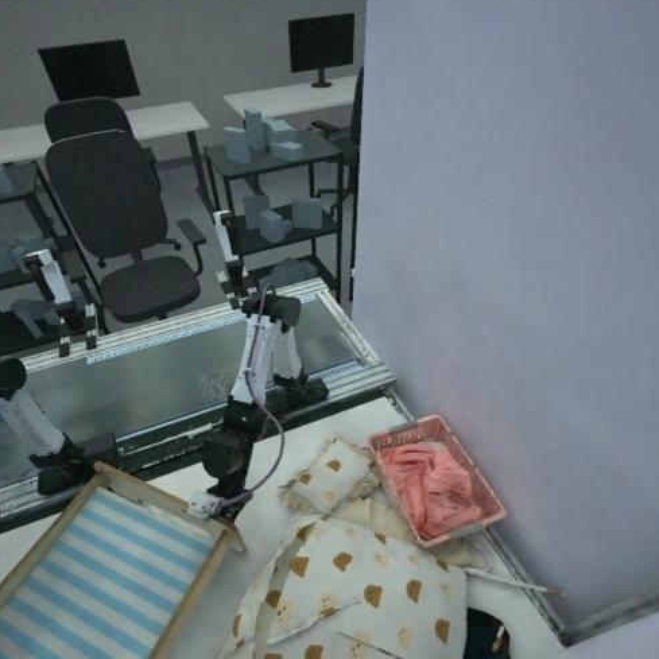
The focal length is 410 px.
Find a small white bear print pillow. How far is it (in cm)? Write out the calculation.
Position in the image: (352, 483)
Opposite edges: (301, 512), (366, 447)
Span in pixels = sqrt((366 - 301)^2 + (512 - 447)^2) = 92 px
Actual span ≈ 23.6 cm
Depth = focal length * actual span / span in pixels = 410 * 23.6 / 92 = 105.2 cm
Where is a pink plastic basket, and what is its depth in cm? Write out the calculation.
Position in the image: (372, 440)
Opposite edges: (397, 424), (465, 534)
Span in pixels = sqrt((465 - 397)^2 + (534 - 424)^2) = 129 px
Actual span ≈ 30.2 cm
Depth = focal length * actual span / span in pixels = 410 * 30.2 / 129 = 96.0 cm
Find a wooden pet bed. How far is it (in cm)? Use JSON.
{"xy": [45, 628], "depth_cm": 77.6}
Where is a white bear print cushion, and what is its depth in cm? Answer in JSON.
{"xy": [326, 640], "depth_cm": 71.0}
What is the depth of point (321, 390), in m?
1.218
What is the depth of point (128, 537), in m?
0.878
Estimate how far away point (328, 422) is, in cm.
117.5
